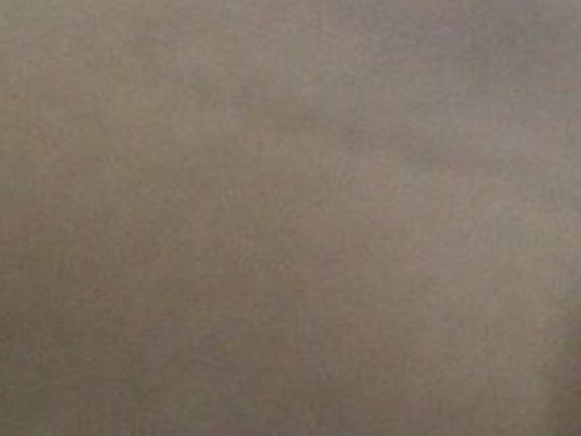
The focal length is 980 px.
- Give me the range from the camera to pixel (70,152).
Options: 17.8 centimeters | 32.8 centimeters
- 32.8 centimeters
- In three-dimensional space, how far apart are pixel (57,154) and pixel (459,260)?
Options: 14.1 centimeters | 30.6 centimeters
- 14.1 centimeters
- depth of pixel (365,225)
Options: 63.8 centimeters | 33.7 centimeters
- 33.7 centimeters
